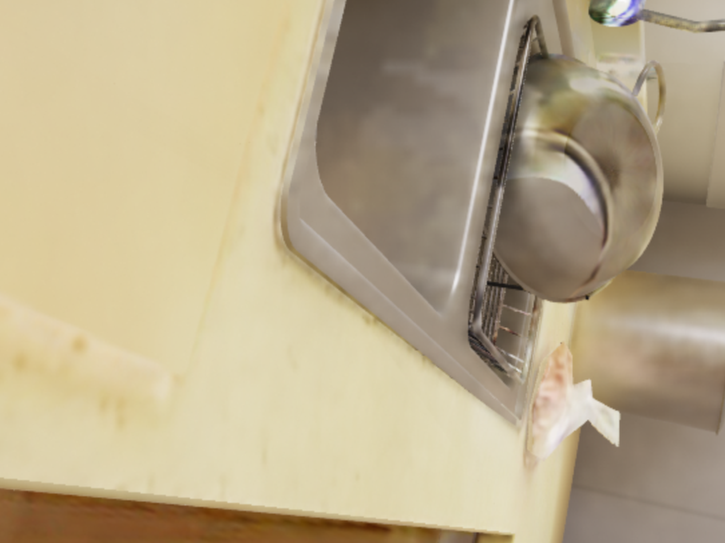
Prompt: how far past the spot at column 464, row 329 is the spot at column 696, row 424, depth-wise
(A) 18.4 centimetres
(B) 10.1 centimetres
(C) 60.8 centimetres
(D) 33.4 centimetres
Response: (C) 60.8 centimetres

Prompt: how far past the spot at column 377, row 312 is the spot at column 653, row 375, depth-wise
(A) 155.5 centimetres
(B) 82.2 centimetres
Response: (B) 82.2 centimetres

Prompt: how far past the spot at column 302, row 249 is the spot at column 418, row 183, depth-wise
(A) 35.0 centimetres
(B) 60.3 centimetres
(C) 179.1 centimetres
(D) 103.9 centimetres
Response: (A) 35.0 centimetres

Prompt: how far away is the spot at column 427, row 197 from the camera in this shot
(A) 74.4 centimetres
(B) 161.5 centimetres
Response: (A) 74.4 centimetres

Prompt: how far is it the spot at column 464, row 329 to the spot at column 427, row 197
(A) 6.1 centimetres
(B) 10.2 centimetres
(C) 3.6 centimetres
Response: (B) 10.2 centimetres

